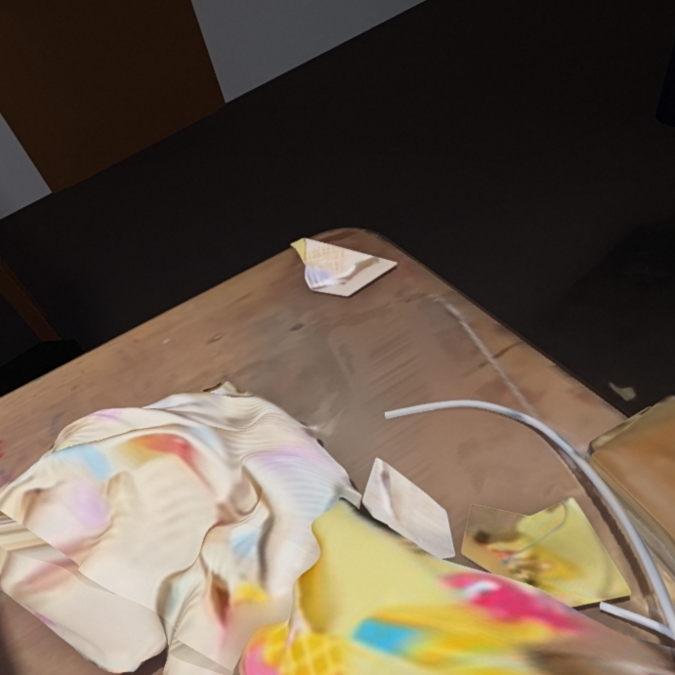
Comparing the cream offcut near column 321, row 275 and point column 419, row 655, the more distant object is the cream offcut near column 321, row 275.
Looking at point column 65, row 446 and point column 510, row 580, the camera sits closer to point column 510, row 580.
Of point column 77, row 502 and point column 669, row 658, the one sitting further away is point column 77, row 502.
